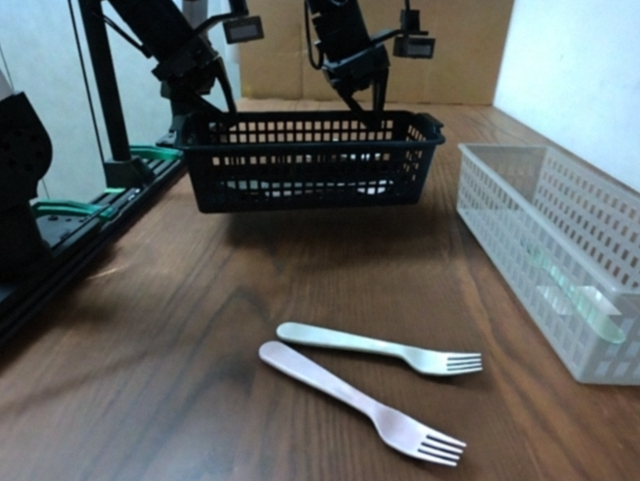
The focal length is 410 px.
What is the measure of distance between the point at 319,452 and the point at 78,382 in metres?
0.183

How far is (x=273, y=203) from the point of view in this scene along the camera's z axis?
1.529 feet

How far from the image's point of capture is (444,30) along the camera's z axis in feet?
3.913

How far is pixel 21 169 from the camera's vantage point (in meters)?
0.327

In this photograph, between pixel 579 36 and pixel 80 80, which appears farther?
pixel 80 80

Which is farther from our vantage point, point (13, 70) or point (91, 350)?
point (13, 70)

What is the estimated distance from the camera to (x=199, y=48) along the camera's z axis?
1.422ft

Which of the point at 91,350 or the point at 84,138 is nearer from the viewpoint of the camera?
the point at 91,350

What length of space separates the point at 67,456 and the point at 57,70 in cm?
145.5

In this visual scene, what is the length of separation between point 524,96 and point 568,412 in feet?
3.274

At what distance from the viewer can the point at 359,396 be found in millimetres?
277

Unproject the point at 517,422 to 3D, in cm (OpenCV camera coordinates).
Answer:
(13.2, 12.2, 27.5)

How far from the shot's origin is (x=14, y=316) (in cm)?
34.1

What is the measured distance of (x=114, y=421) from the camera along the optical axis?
270 mm

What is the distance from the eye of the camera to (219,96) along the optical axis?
4.398 ft

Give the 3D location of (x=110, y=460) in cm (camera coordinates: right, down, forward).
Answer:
(-12.7, 13.2, 24.7)

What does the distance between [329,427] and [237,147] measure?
27.5 cm
